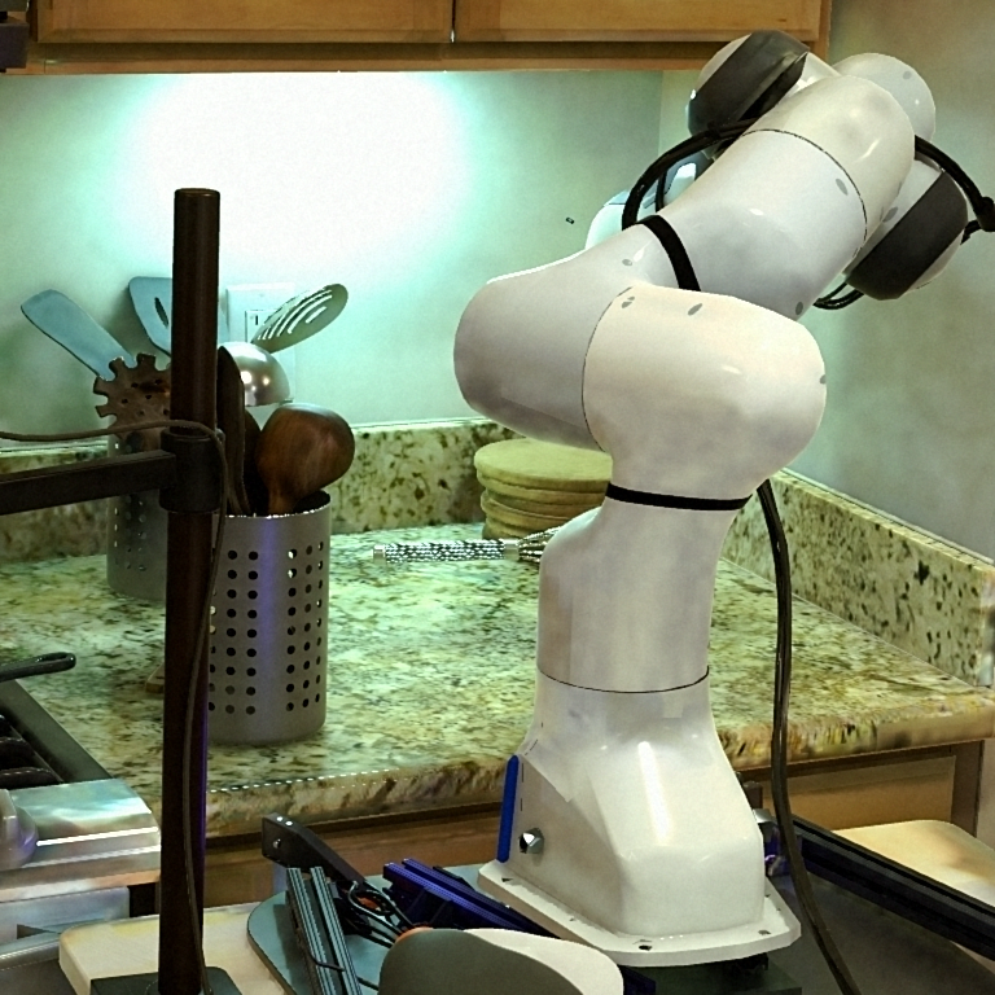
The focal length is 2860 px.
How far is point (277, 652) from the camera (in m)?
2.13
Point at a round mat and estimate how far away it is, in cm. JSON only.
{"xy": [509, 513], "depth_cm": 267.2}
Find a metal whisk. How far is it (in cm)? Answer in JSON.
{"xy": [389, 552], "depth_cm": 257.7}
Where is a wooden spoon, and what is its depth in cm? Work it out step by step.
Pixel: (302, 441)
Opposite edges: (256, 466), (354, 444)
Span in pixels = √((354 - 256)² + (466 - 444)²) = 100 px
True span ≈ 7.8 cm
Depth = focal length × true span / span in pixels = 2860 × 7.8 / 100 = 223.1 cm
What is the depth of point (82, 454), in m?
2.62
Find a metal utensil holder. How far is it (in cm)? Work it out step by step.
Pixel: (258, 715)
Opposite edges: (266, 744), (272, 515)
Span in pixels = √((272 - 266)² + (744 - 515)²) = 229 px
True span ≈ 17.7 cm
Depth = focal length × true span / span in pixels = 2860 × 17.7 / 229 = 221.1 cm
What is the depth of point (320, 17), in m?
2.29
